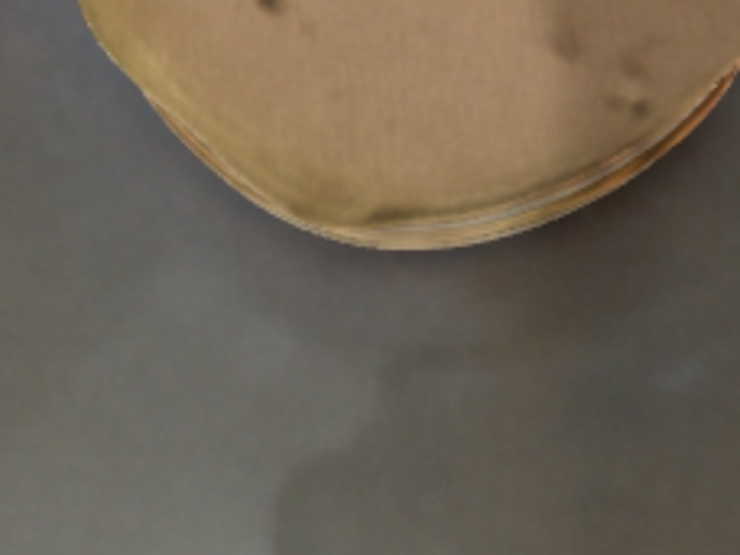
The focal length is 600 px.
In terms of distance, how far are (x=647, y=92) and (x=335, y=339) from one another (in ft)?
0.279

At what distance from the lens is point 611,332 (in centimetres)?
13.2

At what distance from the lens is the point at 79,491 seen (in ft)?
0.433

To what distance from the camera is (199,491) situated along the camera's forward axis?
0.129 metres

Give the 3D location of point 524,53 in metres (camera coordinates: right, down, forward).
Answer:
(0.033, -0.046, 0.131)

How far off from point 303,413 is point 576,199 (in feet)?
0.253

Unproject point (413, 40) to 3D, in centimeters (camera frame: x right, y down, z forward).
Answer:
(1.0, -4.9, 13.4)

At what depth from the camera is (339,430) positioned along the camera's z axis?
131 mm

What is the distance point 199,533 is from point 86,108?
109 millimetres

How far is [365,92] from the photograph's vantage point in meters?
0.132

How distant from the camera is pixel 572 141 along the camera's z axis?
0.124 meters

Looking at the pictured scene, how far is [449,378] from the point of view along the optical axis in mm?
132

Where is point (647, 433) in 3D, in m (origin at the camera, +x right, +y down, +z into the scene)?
(0.062, 0.035, 0.124)

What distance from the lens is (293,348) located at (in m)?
0.138

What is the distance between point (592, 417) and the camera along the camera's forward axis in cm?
12.6
